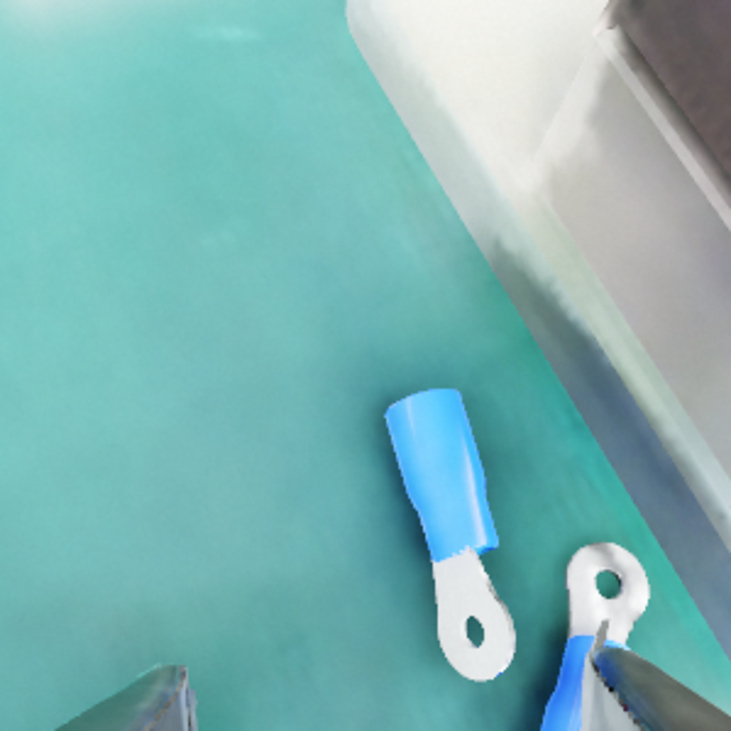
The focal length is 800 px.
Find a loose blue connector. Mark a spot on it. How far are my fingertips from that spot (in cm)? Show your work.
Where the fingertips would meet: pixel (390, 708), depth ≈ 7.6 cm
Loose blue connector: pixel (446, 497), depth ≈ 11.8 cm
Ahead = object depth − fingertip depth = 11.8 − 7.6 = 4.2 cm
Right of the fingertips ≈ 0.7 cm
Down from the fingertips ≈ -1.8 cm
Total distance = √(ahead² + right² + down²) = √(4.2² + 0.7² + (-1.8)²) = 4.6 cm
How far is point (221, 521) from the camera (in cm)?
12.2
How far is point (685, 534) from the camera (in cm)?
12.7
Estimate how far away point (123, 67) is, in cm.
14.6
